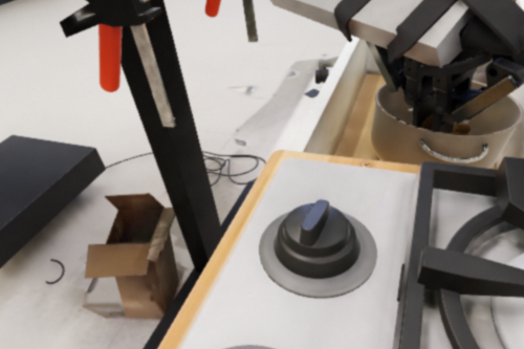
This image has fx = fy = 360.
Looking at the stove knob at column 315, row 239, how wide is it?
It's about 3.2cm across.
Measure the straight-line distance from the stove knob at column 315, row 239 to the carton at column 138, row 234.
Close to 75.9cm.
Does the carton at column 138, row 234 or the stove knob at column 315, row 239 sit farther from the camera?
The carton sits farther back.
